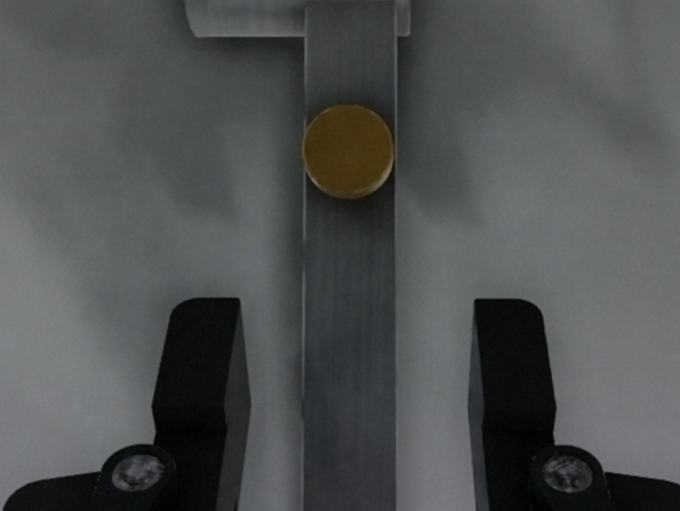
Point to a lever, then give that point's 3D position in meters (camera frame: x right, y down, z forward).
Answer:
[350, 93], at (0.001, -0.021, 0.145)

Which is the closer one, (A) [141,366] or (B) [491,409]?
(B) [491,409]

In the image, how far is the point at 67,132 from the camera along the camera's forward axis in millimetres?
167

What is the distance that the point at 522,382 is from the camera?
0.394 feet

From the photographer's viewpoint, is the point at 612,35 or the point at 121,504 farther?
the point at 612,35

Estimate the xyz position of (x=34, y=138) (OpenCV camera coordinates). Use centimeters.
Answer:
(-4.5, -1.7, 16.7)

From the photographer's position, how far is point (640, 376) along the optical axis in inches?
6.40

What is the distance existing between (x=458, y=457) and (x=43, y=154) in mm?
75

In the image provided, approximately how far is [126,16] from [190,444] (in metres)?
0.074

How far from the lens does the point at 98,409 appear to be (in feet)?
0.542

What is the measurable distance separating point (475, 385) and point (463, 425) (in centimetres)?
3.7

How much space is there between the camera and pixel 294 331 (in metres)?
0.165

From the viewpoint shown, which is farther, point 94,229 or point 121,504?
point 94,229

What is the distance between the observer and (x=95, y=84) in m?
0.167

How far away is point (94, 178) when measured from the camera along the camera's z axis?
16.6 cm

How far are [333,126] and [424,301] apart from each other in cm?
3.9

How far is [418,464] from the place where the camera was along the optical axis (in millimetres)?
163

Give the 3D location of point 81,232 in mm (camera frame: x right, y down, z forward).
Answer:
(-38, -3, 166)
